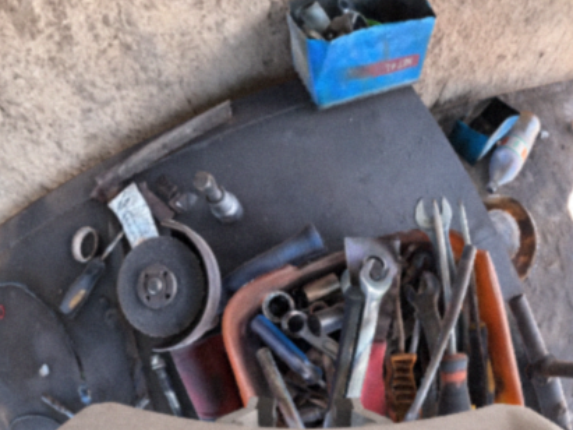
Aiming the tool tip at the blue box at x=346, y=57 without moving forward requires 49mm right and 324mm up.
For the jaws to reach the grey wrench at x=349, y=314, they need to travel 40mm right, 33mm up and 118mm forward.
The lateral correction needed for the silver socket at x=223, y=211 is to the left.
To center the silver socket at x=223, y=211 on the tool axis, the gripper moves 94mm left and 137mm up.
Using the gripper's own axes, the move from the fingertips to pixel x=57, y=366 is 384mm left, 100mm down and 183mm forward.
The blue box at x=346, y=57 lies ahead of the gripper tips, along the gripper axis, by 151mm.
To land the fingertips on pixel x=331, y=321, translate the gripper 24mm right, 23mm up and 134mm forward.
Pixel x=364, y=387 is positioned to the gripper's right.
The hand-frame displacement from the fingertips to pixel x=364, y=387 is 57mm right, 43mm down and 118mm forward.
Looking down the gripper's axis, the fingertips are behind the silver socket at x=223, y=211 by 173mm.
